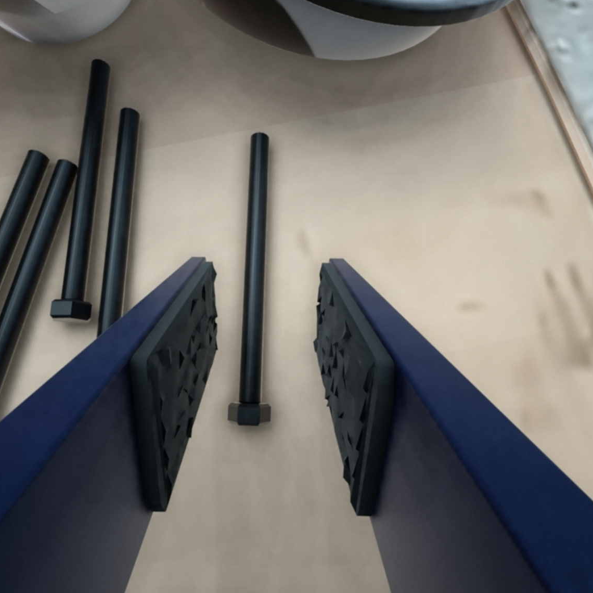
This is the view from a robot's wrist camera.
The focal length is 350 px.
[INFO] required TCP move to reach the long bolt at [114, 254]: Left by 5.0 cm, up by 0.9 cm and forward by 2.5 cm
[INFO] sideways and up-down TCP shift to the surface at [104, 210]: Left by 5.9 cm and up by 2.1 cm
[INFO] fingertip-to-long black bolt at [256, 247] displacement: Left by 0.4 cm, up by 1.1 cm and forward by 2.7 cm
[INFO] jaw tip to the surface at [491, 324] distance: 7.9 cm
